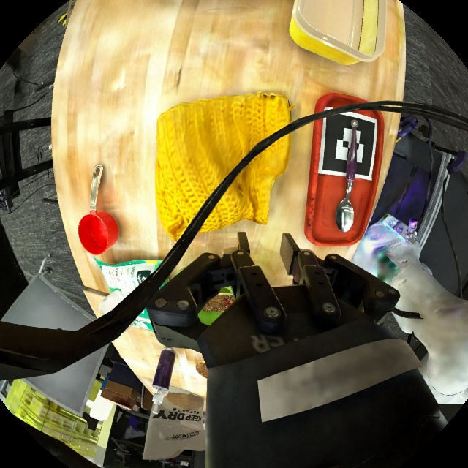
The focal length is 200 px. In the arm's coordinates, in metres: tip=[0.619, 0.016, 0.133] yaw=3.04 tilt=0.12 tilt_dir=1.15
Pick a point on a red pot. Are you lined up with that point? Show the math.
Red pot: pixel (96, 224)
Where the gripper would land: (256, 209)
Error right in the picture ≈ -0.278 m
Error up in the picture ≈ -0.051 m
Picture right, in the arm's axes = (cos(yaw), sin(yaw)) = (cos(3.04), sin(3.04)) = (-0.995, 0.101)
Picture up, in the arm's axes = (-sin(yaw), cos(yaw)) = (-0.101, -0.995)
Move = error right × picture right + error up × picture up = -0.278 × (-0.995, 0.101) + (-0.051) × (-0.101, -0.995) = (0.282, 0.023) m
Goal = tip + move = (0.619, 0.016) + (0.282, 0.023) = (0.901, 0.039) m
Length of the move = √(0.282² + 0.023²) = 0.283 m
Lined up (within 0.02 m)? 0.283 ≥ 0.02, so no
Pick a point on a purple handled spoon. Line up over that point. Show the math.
Purple handled spoon: pixel (343, 209)
Where the gripper would land: (256, 209)
Error right in the picture ≈ 0.143 m
Error up in the picture ≈ -0.005 m
Picture right, in the arm's axes = (cos(yaw), sin(yaw)) = (cos(3.04), sin(3.04)) = (-0.995, 0.101)
Picture up, in the arm's axes = (-sin(yaw), cos(yaw)) = (-0.101, -0.995)
Move = error right × picture right + error up × picture up = 0.143 × (-0.995, 0.101) + (-0.005) × (-0.101, -0.995) = (-0.142, 0.019) m
Goal = tip + move = (0.619, 0.016) + (-0.142, 0.019) = (0.477, 0.035) m
Length of the move = √((-0.142)² + 0.019²) = 0.143 m
Lined up before moving (within 0.02 m)? 0.143 ≥ 0.02, so no
